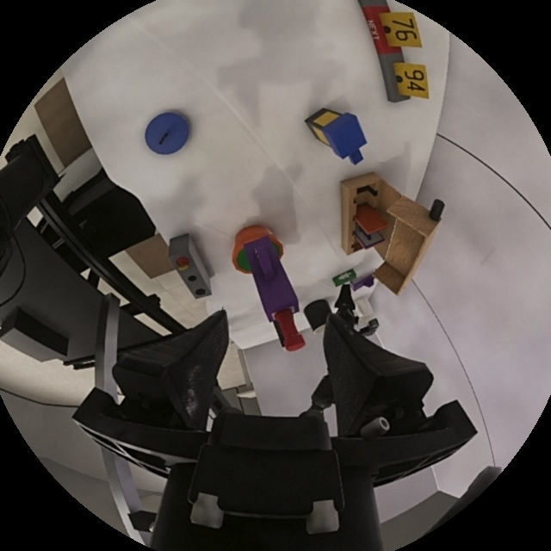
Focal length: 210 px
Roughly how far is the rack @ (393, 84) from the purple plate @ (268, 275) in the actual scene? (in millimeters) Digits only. 340
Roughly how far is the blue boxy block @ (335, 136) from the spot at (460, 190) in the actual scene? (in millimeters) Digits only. 330
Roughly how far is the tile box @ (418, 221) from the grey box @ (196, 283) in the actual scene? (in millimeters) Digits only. 385
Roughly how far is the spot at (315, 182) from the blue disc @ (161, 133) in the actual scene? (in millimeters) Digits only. 248
